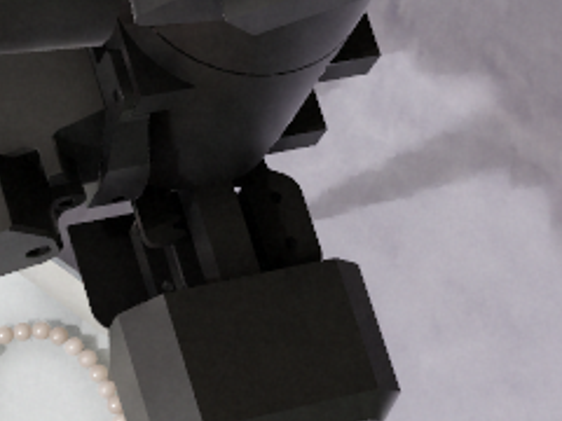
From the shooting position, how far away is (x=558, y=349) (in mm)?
708

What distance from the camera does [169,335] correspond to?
523mm

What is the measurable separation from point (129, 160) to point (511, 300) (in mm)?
227

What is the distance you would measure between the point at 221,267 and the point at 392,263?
0.18 meters

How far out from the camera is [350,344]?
1.749ft

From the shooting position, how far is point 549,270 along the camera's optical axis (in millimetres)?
715

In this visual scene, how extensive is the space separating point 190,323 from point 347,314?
0.04 metres

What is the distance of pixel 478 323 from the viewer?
70.8cm

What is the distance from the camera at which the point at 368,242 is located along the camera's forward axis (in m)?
0.71

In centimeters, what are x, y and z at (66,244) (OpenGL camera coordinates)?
(-6.5, -1.0, -70.2)

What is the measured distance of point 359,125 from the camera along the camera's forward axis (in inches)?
28.40

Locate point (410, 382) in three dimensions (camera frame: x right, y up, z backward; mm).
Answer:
(40, -53, -701)

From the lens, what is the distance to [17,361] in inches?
27.10

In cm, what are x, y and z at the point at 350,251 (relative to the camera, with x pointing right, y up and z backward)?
(2.1, -1.3, -71.0)

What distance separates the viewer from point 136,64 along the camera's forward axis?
494 millimetres

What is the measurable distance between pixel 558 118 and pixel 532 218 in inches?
1.36

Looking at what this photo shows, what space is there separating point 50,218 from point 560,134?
0.870ft
